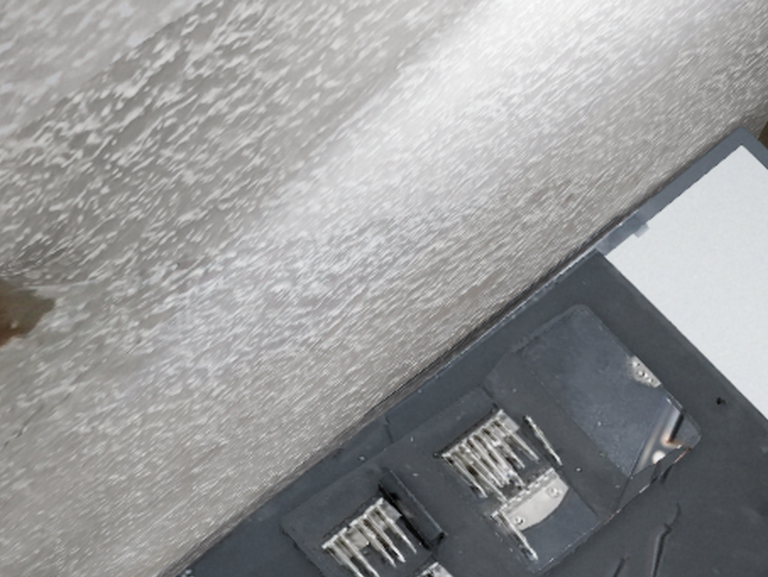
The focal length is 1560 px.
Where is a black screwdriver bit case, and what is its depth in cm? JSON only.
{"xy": [460, 560], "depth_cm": 80.2}
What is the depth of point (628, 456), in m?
0.815
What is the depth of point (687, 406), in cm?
82.5
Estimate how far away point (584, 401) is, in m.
0.826
